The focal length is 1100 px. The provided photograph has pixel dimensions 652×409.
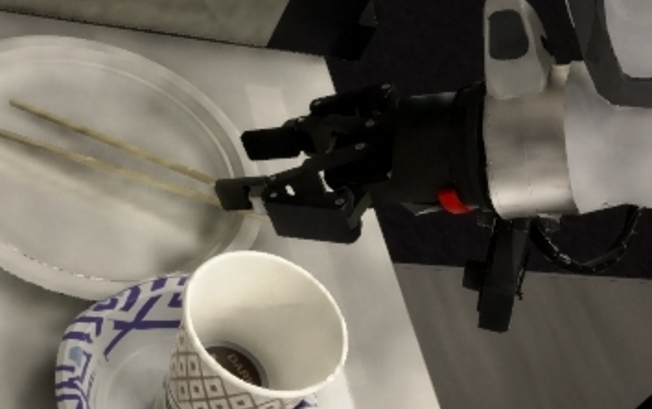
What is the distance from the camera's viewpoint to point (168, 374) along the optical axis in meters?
0.581

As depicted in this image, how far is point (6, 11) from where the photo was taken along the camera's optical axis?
2.632 ft

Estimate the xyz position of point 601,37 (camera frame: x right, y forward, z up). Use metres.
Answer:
(0.143, 0.570, 0.086)

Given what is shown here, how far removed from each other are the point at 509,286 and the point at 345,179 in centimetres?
11.8

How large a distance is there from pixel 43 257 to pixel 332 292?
19.6cm

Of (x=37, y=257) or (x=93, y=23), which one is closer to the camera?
(x=37, y=257)

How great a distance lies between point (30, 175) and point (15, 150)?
0.89 inches

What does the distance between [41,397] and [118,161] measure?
19.5 centimetres

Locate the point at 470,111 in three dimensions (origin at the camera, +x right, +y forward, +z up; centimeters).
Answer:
(8.3, 63.2, 5.3)

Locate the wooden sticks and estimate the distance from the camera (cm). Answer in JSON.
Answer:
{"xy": [205, 177], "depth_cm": 74.1}

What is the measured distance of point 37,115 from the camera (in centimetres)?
73.9

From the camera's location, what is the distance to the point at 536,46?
0.627 m

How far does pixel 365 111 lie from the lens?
75.0 cm

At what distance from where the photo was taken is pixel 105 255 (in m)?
0.691

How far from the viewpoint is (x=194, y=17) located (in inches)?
33.40

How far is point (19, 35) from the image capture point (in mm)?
792
